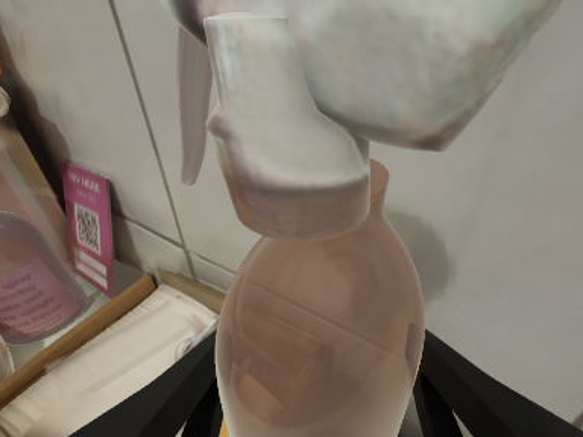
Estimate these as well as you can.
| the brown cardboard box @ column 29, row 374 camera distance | 0.261 m |
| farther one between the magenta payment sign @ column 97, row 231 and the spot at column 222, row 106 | the magenta payment sign @ column 97, row 231 |
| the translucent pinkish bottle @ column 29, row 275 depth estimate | 0.346 m |
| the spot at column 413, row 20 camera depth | 0.032 m |
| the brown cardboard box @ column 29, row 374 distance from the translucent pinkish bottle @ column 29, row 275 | 0.124 m |
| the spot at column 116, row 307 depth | 0.311 m |
